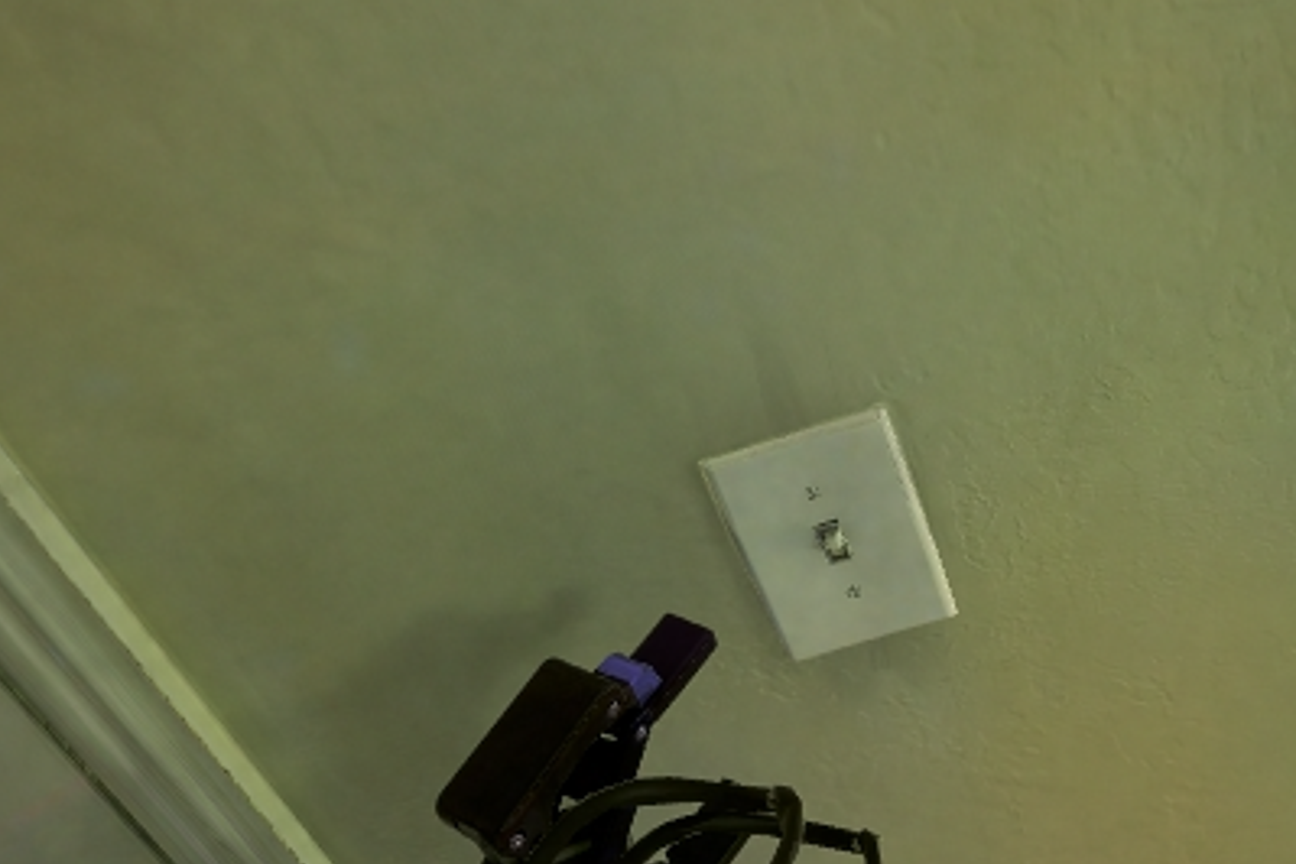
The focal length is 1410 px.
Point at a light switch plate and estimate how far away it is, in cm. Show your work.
Pixel: (784, 479)
Edge pixels: (744, 566), (921, 507)
Span in pixels = sqrt((921 - 744)**2 + (566 - 507)**2) = 187 px
Actual span ~ 8.1 cm
Depth = focal length * actual span / span in pixels = 1410 * 8.1 / 187 = 61.1 cm
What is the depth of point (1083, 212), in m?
0.539
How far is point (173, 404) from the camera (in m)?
0.549
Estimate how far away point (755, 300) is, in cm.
54.6
